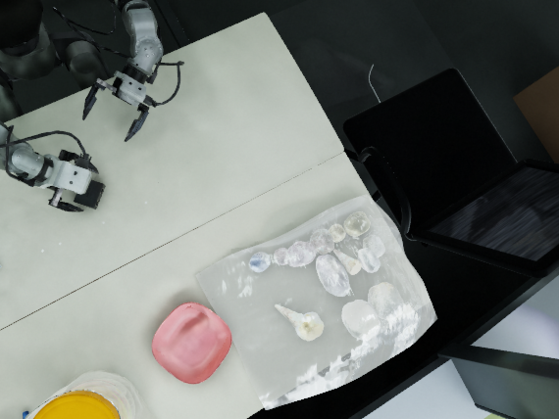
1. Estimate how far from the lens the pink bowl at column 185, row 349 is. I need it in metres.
From the lens, the pink bowl at column 185, row 349 is about 0.911 m away.
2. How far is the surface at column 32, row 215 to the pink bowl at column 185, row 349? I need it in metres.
The distance from the surface at column 32, row 215 to the pink bowl at column 185, row 349 is 0.423 m.
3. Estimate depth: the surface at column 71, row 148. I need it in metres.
Relative to the camera, the surface at column 71, row 148 sits at a depth of 0.963 m.
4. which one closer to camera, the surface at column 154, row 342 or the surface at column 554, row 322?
Comparing the surface at column 154, row 342 with the surface at column 554, row 322, the nearer to the camera is the surface at column 154, row 342.
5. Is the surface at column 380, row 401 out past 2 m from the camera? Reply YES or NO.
NO
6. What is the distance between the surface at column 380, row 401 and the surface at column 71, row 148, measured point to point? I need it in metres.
distance from the surface at column 380, row 401 to the surface at column 71, row 148 is roughly 1.081 m
